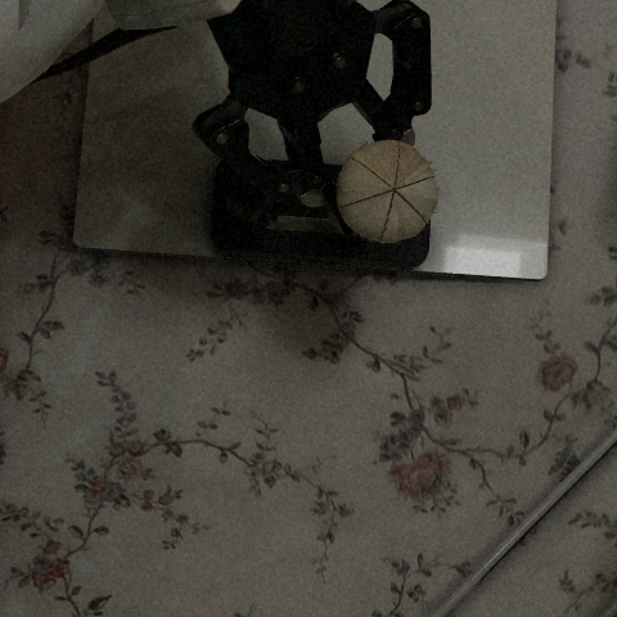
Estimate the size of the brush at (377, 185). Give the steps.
True size ≈ 5.7 cm
Endpoints: (344, 160), (428, 223)
Size in pixels = √((428 - 344)² + (223 - 160)²) = 105 px
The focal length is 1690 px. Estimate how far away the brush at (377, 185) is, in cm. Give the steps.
Distance = focal length × true size / size in pixels = 1690 × 5.7 / 105 = 91.7 cm
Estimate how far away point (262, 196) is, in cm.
102.6
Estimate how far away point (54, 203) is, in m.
1.078
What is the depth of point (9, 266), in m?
1.070
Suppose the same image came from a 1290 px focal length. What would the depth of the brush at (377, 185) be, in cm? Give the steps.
Distance = focal length × true size / size in pixels = 1290 × 5.7 / 105 = 70.0 cm
